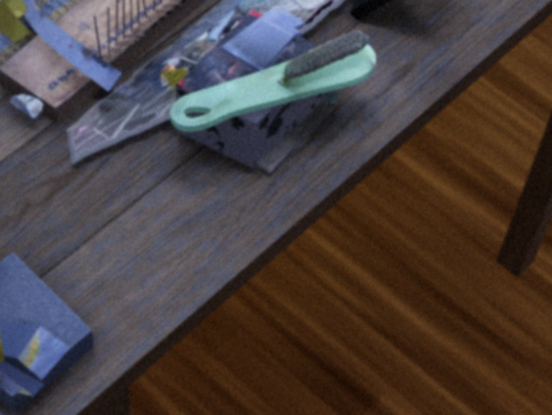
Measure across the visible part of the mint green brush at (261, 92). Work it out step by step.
Real span ≈ 18.7 cm
Edges: (174, 126), (373, 50)
Apparent span = √((373 - 174)² + (126 - 50)²) = 213 px
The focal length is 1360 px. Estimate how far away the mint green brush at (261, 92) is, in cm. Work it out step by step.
Distance from the camera = focal length · real span / apparent span = 1360 · 18.7 / 213 = 119.4 cm
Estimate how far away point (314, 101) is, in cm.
119.6
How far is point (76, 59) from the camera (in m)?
1.200
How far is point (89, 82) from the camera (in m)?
1.193
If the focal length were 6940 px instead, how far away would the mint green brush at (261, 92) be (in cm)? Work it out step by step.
Distance from the camera = focal length · real span / apparent span = 6940 · 18.7 / 213 = 609.3 cm
